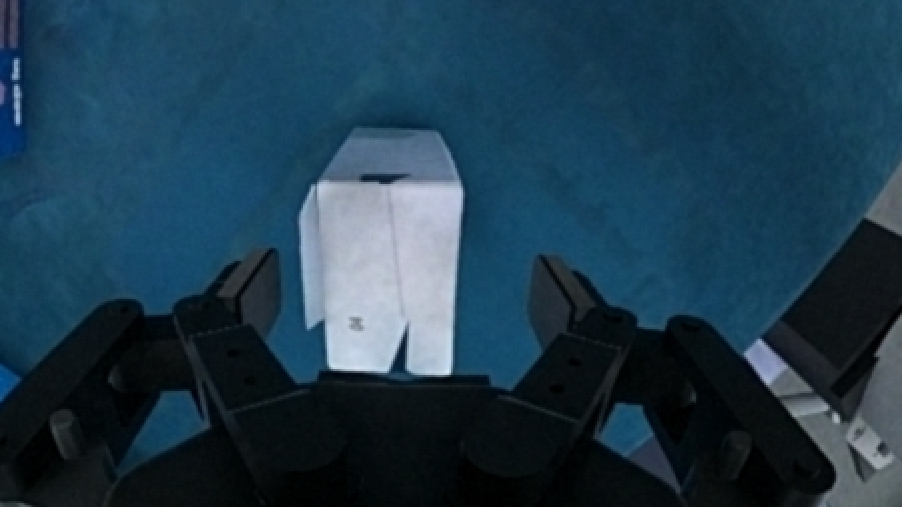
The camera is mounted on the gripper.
To line the gripper up with point (857, 372), it should move 0.372 m right and 0.145 m down.
Projected onto the approach axis, the distance from the fingertips to point (857, 372) comes to 0.096 m.
Along where the gripper points, the separation between its tips and point (420, 154) is 0.034 m.
The horizontal offset in the image from the tool tip to point (420, 154) is 0.004 m right.
